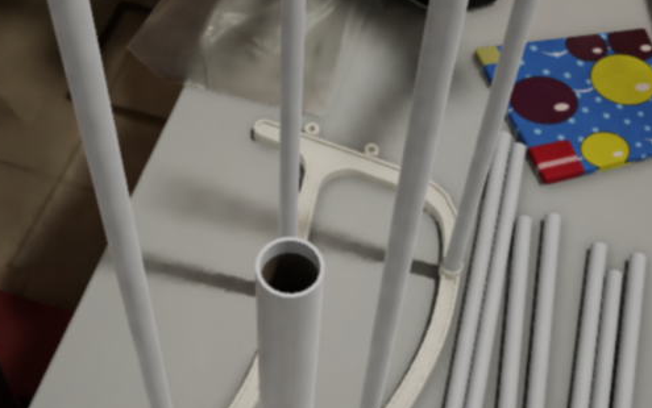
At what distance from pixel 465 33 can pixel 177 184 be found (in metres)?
0.264

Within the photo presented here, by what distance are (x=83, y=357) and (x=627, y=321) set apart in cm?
35.5

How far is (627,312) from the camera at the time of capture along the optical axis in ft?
2.362

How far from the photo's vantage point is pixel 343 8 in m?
0.860

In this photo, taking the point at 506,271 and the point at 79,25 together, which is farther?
the point at 506,271

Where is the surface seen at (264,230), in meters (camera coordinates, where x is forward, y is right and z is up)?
(0.753, -0.043, -0.019)

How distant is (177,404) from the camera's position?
68.1cm

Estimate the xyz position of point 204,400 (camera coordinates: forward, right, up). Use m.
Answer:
(0.684, -0.077, -0.125)

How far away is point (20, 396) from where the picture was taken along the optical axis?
4.542 ft

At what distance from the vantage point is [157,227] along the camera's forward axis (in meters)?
0.752

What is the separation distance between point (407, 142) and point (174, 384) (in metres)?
0.363

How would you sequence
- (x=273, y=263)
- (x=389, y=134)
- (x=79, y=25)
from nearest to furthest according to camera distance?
1. (x=273, y=263)
2. (x=79, y=25)
3. (x=389, y=134)

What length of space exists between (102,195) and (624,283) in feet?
1.552

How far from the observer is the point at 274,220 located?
0.758 m

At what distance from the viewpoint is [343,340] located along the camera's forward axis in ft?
2.332

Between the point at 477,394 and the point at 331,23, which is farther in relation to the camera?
the point at 331,23

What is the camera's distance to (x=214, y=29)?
2.754 feet
